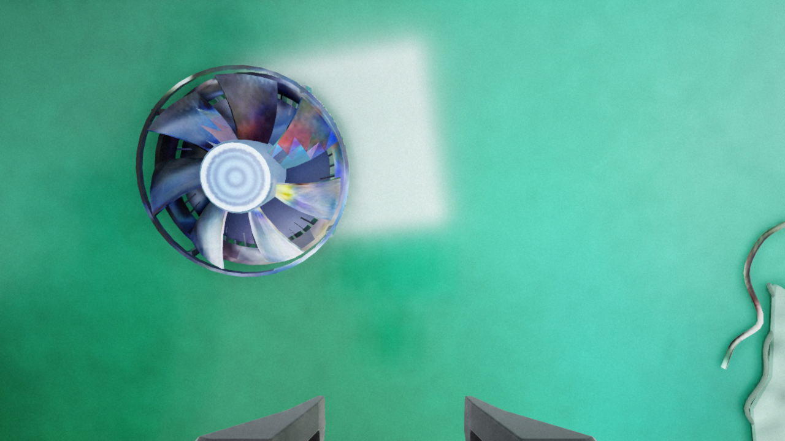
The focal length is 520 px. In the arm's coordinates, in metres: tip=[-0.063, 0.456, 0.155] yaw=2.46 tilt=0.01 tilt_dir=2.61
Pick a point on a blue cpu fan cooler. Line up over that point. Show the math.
Blue cpu fan cooler: at (250, 180)
Spot straight below the gripper: (392, 325)
Error right in the image ≈ -0.060 m
Error up in the image ≈ 0.085 m
Image right, in the arm's axes = (cos(yaw), sin(yaw)) = (cos(2.46), sin(2.46)) = (-0.777, 0.630)
Image up, in the arm's axes = (-sin(yaw), cos(yaw)) = (-0.630, -0.777)
Move = error right * image right + error up * image up = -0.060 * (-0.777, 0.630) + 0.085 * (-0.630, -0.777) = (-0.007, -0.104) m
Target = tip + move = (-0.063, 0.456) + (-0.007, -0.104) = (-0.070, 0.352) m
Distance to move = sqrt((-0.007)^2 + (-0.104)^2) = 0.104 m
Already lined up (within 0.02 m)? 0.104 >= 0.02, so no
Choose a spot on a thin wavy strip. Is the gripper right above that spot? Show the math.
Thin wavy strip: at (754, 328)
Spot straight below the gripper: (392, 325)
Error right in the image ≈ 0.198 m
Error up in the image ≈ -0.001 m
Image right, in the arm's axes = (cos(yaw), sin(yaw)) = (cos(2.46), sin(2.46)) = (-0.777, 0.630)
Image up, in the arm's axes = (-sin(yaw), cos(yaw)) = (-0.630, -0.777)
Move = error right * image right + error up * image up = 0.198 * (-0.777, 0.630) + (-0.001) * (-0.630, -0.777) = (-0.153, 0.126) m
Target = tip + move = (-0.063, 0.456) + (-0.153, 0.126) = (-0.216, 0.582) m
Distance to move = sqrt((-0.153)^2 + 0.126^2) = 0.198 m
Lined up (within 0.02 m)? 0.198 >= 0.02, so no
